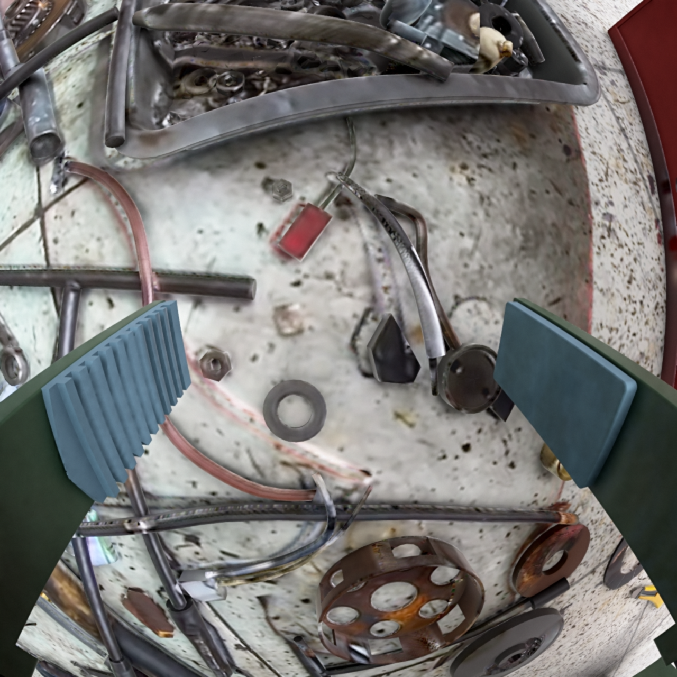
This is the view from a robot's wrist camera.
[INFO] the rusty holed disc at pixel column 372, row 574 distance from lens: 5 in.
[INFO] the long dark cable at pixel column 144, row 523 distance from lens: 5 in.
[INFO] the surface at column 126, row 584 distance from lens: 6 in.
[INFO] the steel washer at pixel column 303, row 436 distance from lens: 6 in.
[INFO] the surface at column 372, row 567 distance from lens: 6 in.
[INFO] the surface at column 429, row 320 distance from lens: 5 in.
